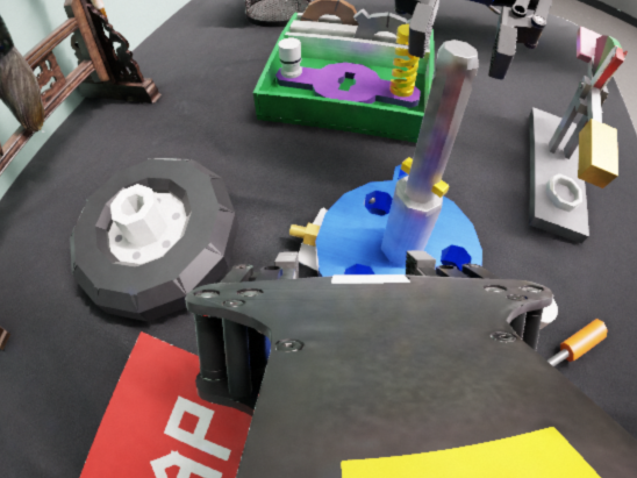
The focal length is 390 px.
1. The purple plate seen at (362, 78) and the spot at pixel (4, 433): which is further from the camera?
the purple plate seen at (362, 78)
2. How far from the purple plate seen at (362, 78) is the wheel seen at (157, 244)?
211 mm
3. I'd like to know which is nearer the camera: the grey stand seen at (556, 138) or the wheel seen at (157, 244).
the wheel
